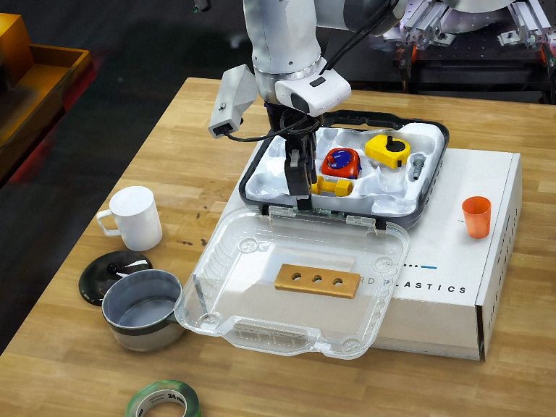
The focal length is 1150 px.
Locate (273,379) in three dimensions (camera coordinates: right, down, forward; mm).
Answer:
(-7, 244, 1647)

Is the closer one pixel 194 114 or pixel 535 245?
pixel 535 245

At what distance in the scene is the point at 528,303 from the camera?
167.5cm

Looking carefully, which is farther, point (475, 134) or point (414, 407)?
point (475, 134)

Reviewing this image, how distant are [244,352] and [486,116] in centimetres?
64.1

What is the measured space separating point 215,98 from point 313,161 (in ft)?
2.050

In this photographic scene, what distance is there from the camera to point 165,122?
2.162 metres

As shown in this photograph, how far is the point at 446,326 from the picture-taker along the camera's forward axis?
62.22 inches

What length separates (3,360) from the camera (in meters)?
1.763

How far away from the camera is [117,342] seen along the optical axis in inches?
68.99

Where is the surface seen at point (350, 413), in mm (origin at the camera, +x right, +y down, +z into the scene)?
(98, 280, 1579)

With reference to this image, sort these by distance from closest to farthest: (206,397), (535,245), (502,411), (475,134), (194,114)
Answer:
(502,411) → (206,397) → (535,245) → (475,134) → (194,114)

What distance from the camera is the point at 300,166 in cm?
149.6

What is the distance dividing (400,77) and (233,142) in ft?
1.109

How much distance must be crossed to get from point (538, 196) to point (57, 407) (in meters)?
0.814

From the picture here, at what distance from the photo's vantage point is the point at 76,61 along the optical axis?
3310 mm

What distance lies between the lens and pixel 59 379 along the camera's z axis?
1715mm
